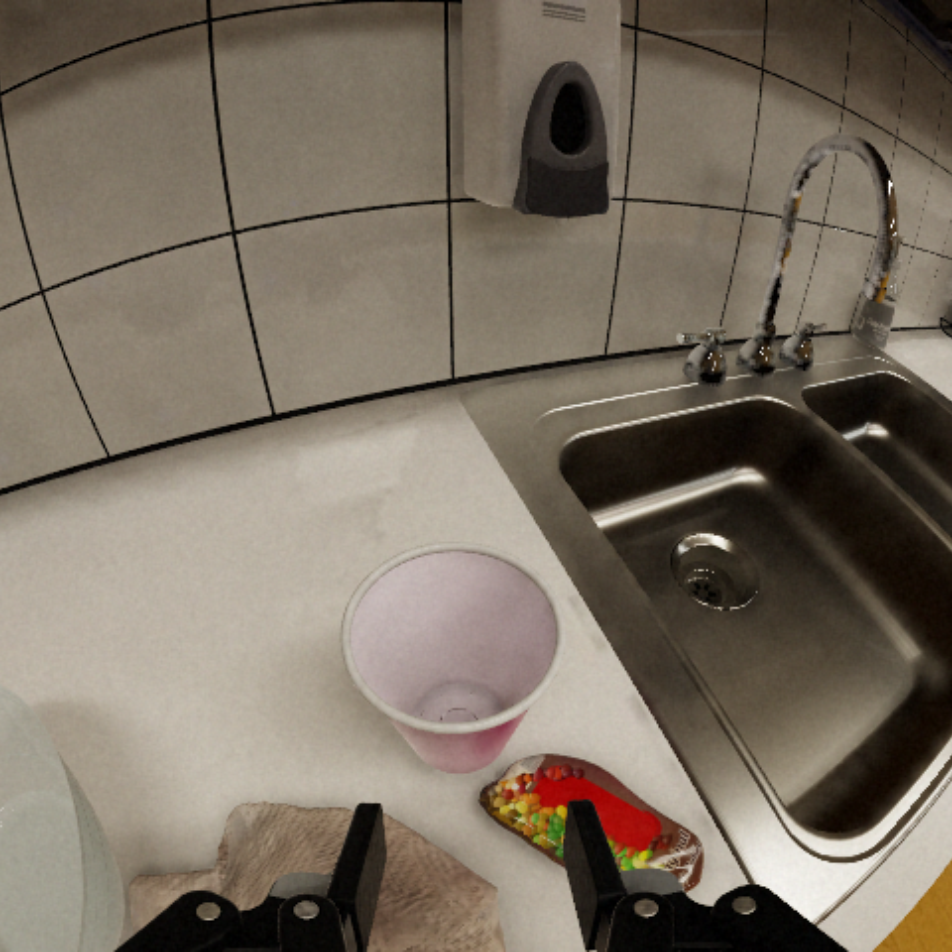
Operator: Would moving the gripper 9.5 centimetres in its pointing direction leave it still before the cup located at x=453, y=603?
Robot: Yep.
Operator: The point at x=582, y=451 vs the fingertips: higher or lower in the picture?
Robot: Higher.
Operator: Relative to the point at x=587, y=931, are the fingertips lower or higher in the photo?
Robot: Higher.
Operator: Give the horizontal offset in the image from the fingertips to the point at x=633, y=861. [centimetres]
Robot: 8.1 centimetres to the right.
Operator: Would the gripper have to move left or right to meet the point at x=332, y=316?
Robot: Left.
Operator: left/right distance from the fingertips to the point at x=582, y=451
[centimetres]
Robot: 11.2 centimetres to the right.
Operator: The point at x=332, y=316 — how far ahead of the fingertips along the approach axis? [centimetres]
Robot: 34.7 centimetres.
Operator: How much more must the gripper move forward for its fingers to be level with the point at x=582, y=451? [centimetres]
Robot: 38.5 centimetres.
